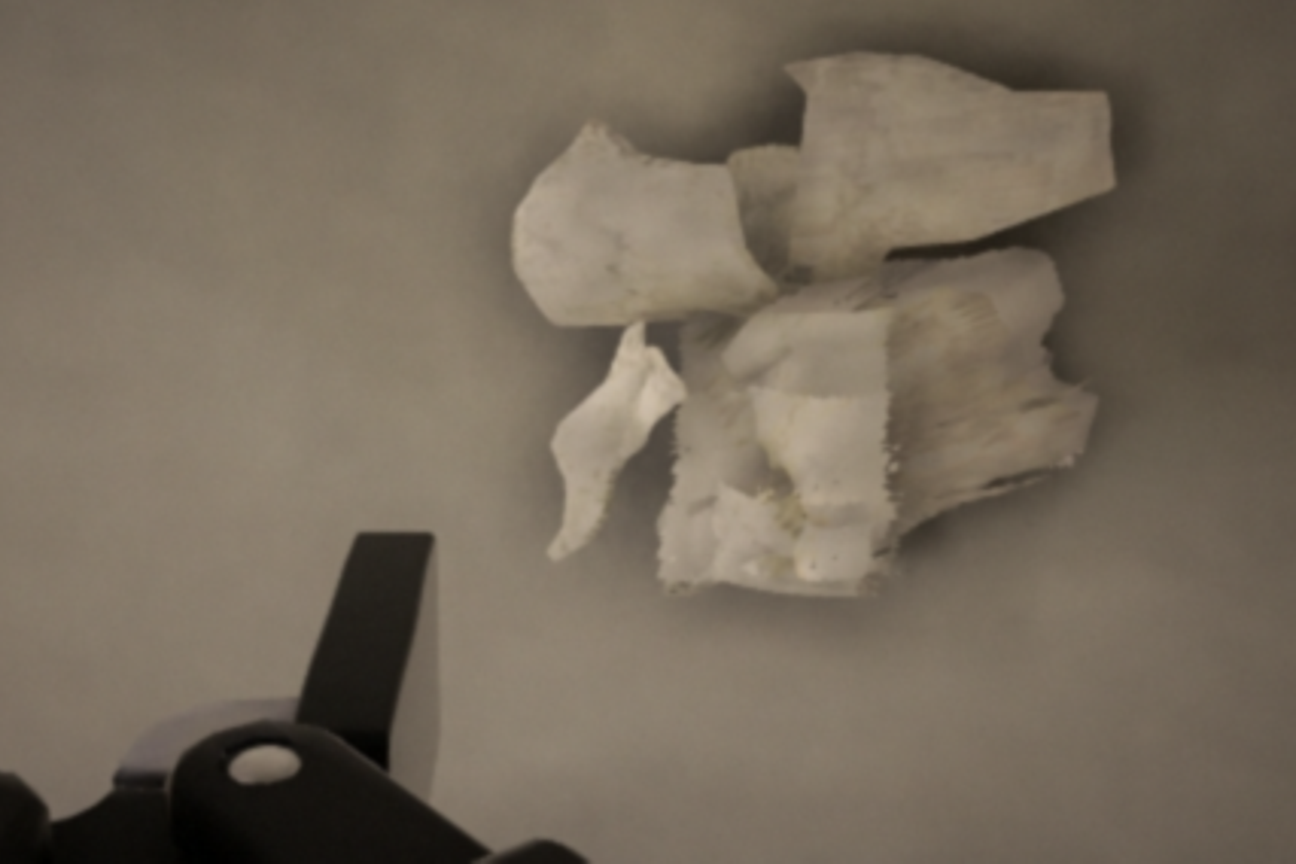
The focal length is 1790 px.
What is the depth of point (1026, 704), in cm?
24.1
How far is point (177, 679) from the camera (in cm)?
24.2
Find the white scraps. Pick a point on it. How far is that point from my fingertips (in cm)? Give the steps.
Where the fingertips would meet: at (899, 584), depth ≈ 16.9 cm
White scraps: at (956, 387), depth ≈ 21.1 cm
Ahead = object depth − fingertip depth = 21.1 − 16.9 = 4.2 cm
Right of the fingertips ≈ 1.4 cm
Down from the fingertips ≈ -1.8 cm
Total distance = √(ahead² + right² + down²) = √(4.2² + 1.4² + (-1.8)²) = 4.8 cm
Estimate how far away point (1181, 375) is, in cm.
22.0
